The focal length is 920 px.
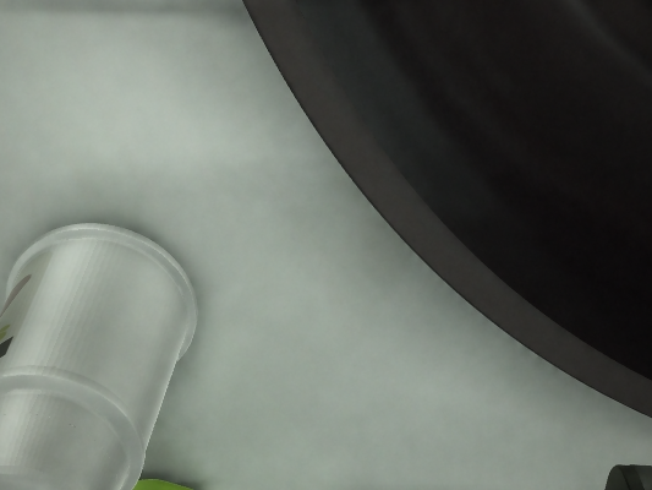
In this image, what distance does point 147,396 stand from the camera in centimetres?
19.0

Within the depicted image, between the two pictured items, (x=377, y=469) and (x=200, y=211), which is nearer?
(x=200, y=211)

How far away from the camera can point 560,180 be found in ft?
0.604

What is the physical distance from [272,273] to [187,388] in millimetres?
43

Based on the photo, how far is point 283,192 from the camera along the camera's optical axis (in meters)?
0.211

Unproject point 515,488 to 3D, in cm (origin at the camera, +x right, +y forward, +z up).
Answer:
(5.3, 25.7, -6.7)

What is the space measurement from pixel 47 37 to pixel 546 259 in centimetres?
11.1

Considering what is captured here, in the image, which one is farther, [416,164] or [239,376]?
[239,376]

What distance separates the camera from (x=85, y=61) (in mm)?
196

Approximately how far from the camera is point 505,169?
0.571 feet

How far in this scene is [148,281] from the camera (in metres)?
0.210

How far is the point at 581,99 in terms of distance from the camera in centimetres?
18.9

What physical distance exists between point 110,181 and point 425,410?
0.329 ft

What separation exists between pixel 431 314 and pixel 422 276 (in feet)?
0.037

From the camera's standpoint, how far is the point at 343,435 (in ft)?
0.814

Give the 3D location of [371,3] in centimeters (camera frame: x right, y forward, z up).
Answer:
(0.8, 15.5, 4.1)

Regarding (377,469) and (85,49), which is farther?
(377,469)

